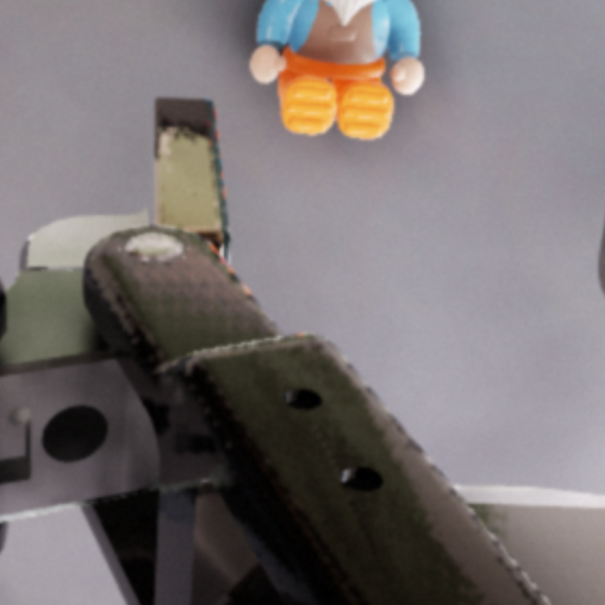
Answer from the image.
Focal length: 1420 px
Q1. i need the depth for the small toy at x=319, y=24
(Unit: m) Just the number.
A1. 0.204

Q2. Can you tell me which is farther away, point x=175, y=166 or point x=93, y=597?
A2. point x=93, y=597

Q3. Which sits further from the lens, point x=545, y=528 or point x=358, y=158?
A3. point x=358, y=158

